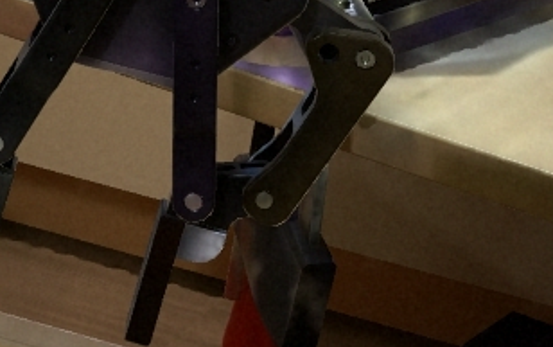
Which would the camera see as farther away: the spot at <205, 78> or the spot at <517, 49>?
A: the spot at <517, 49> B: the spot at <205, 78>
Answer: A
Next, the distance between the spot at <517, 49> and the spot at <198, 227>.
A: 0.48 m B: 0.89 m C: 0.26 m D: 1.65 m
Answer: A
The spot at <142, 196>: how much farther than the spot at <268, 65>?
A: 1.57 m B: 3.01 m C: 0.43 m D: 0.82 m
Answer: A
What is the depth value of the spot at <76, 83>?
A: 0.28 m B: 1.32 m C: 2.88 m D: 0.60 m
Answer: C
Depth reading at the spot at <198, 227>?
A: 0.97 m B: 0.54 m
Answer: A
